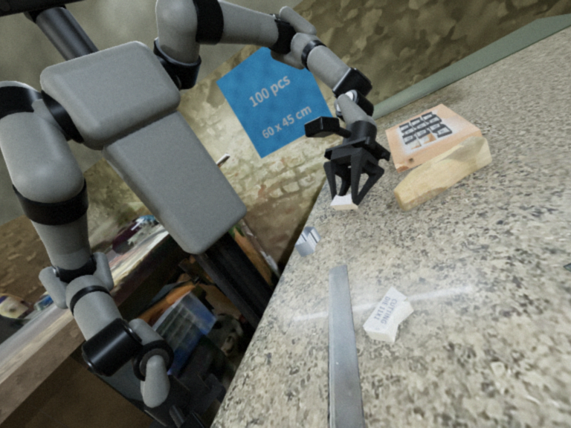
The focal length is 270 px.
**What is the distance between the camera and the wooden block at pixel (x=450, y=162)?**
~0.357 m.

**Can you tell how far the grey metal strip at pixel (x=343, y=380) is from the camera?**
~0.223 m.

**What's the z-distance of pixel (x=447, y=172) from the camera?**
~0.360 m.

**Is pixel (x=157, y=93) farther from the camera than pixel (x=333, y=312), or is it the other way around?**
Pixel (x=157, y=93).

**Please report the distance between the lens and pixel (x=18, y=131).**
~0.412 m.

